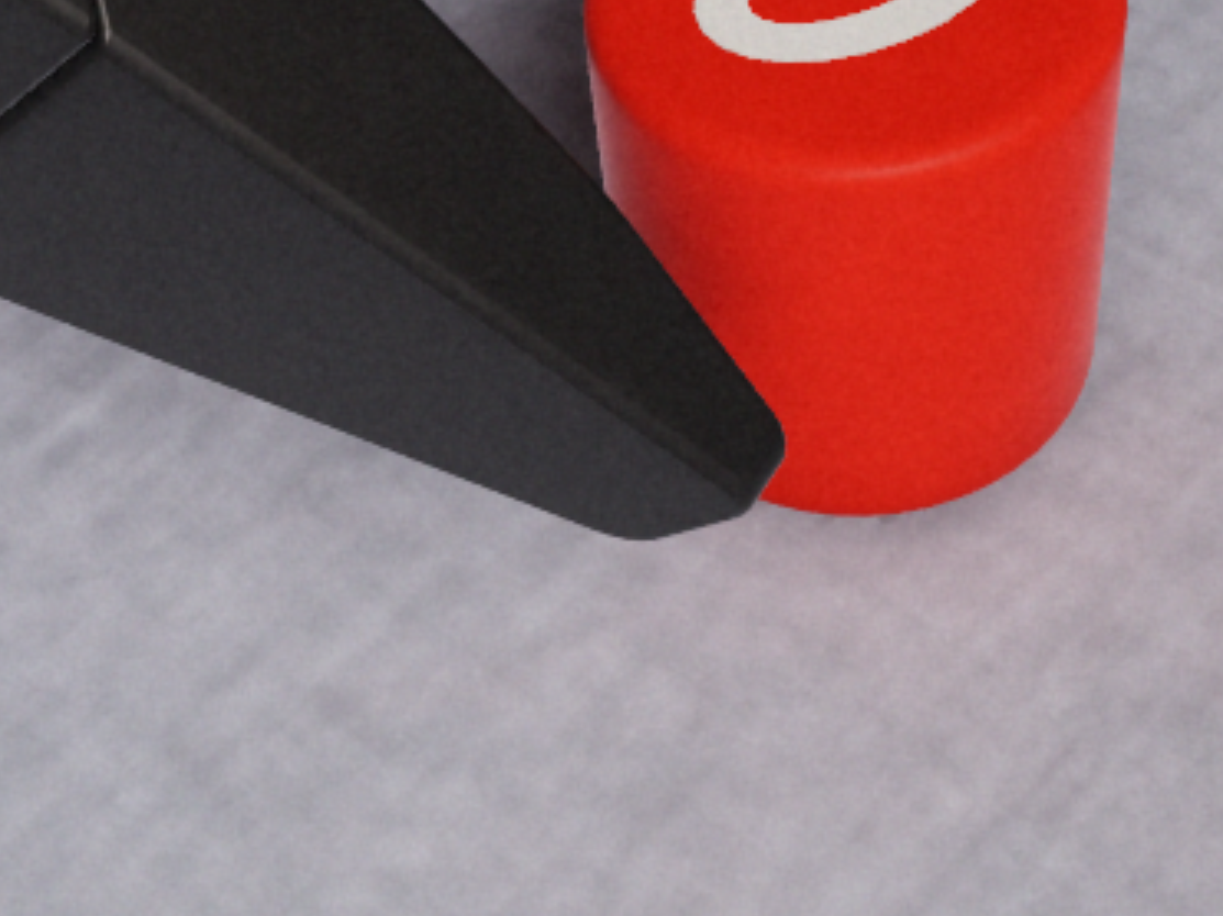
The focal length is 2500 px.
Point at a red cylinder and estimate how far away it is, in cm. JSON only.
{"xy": [898, 215], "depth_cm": 12.3}
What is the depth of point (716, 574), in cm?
14.2
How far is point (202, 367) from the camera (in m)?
0.107
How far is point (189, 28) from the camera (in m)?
0.086
